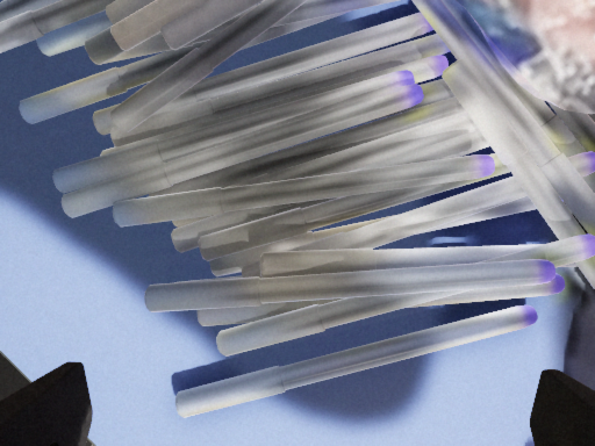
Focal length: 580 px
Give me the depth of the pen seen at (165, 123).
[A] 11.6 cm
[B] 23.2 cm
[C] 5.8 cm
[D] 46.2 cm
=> B
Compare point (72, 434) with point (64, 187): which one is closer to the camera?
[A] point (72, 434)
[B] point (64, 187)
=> A
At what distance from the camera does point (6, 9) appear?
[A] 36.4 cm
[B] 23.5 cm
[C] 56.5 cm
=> B
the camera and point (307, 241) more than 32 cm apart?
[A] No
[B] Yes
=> A
